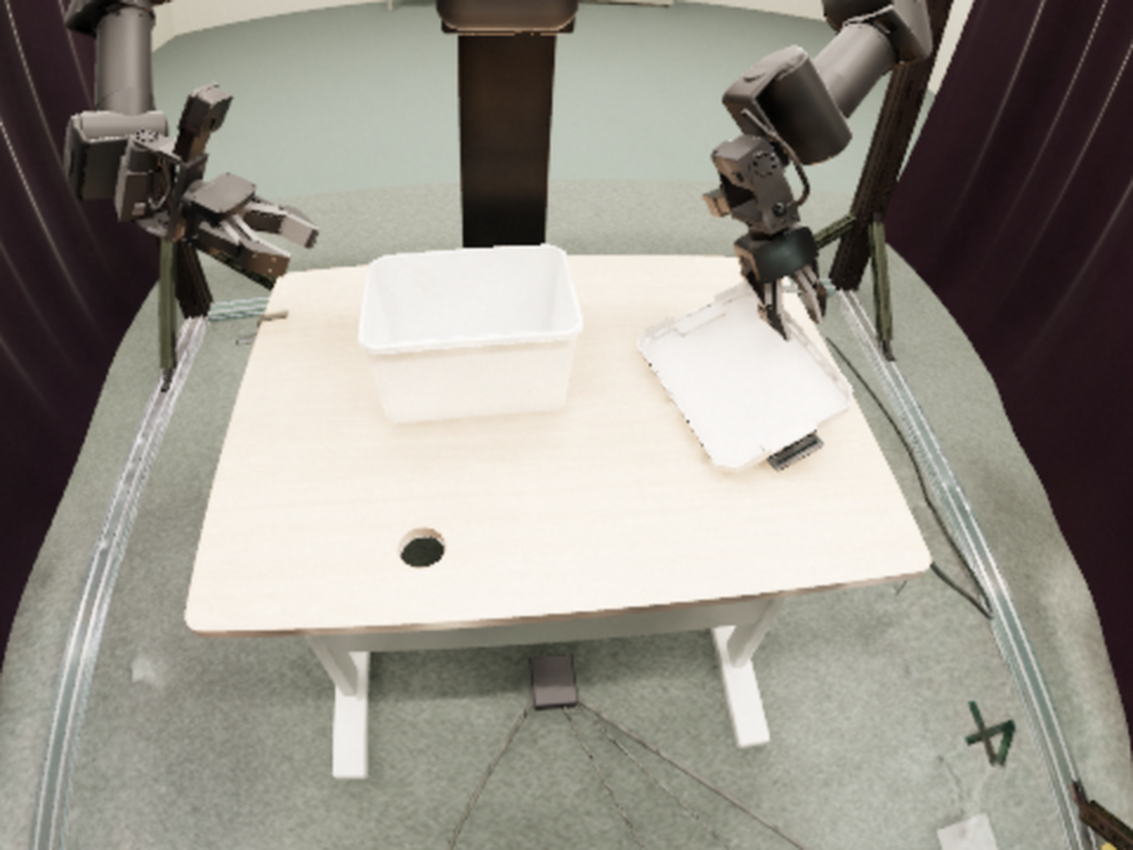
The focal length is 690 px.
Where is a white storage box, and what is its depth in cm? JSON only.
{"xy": [482, 348], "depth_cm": 69.0}
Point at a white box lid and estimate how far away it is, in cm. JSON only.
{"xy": [744, 362], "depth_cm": 82.6}
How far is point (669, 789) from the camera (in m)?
1.11
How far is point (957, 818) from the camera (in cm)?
109.6
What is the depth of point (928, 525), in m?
1.54
